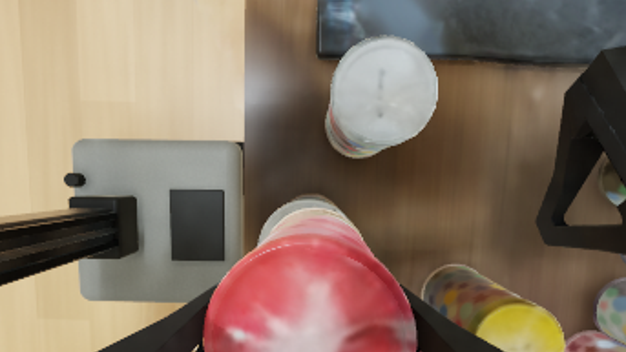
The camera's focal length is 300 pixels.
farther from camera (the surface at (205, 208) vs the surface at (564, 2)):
surface at (205, 208)
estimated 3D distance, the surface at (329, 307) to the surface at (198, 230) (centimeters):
80.7
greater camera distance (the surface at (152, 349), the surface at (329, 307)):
surface at (329, 307)
